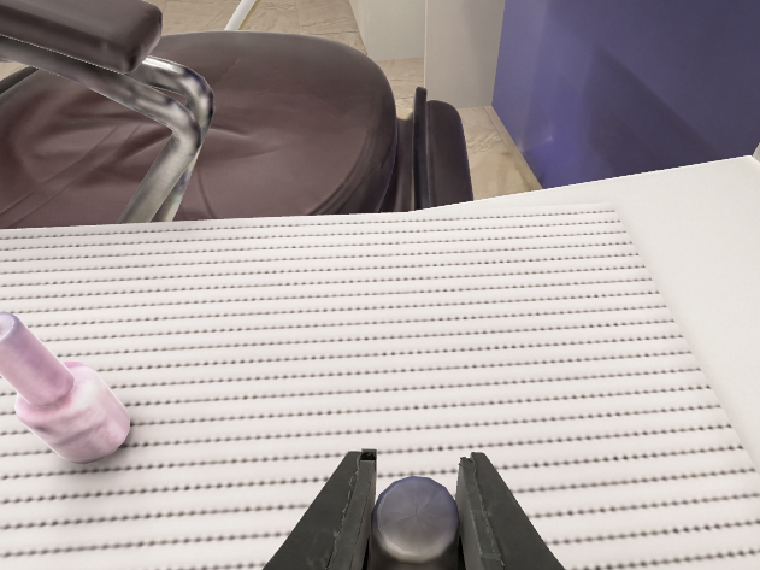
The nail polish bottle at 93,432 is located 155 millimetres from the end effector's fingertips.
